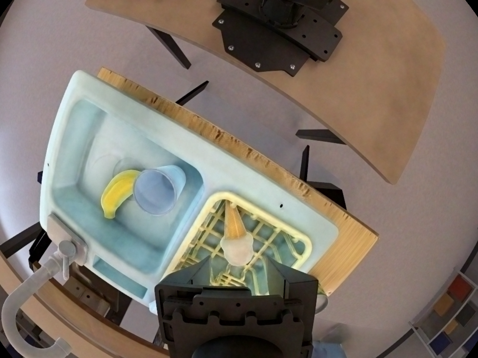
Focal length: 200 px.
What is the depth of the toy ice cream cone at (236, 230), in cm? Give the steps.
True size: about 7.2 cm
Opposite edges: (236, 208), (236, 266)
Size in the image = 266 - 208 = 58 px
Depth = focal length * true size / size in the image = 200 * 7.2 / 58 = 24.8 cm
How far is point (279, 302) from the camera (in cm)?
9.3
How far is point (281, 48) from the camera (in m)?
0.26
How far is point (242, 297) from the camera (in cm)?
9.4
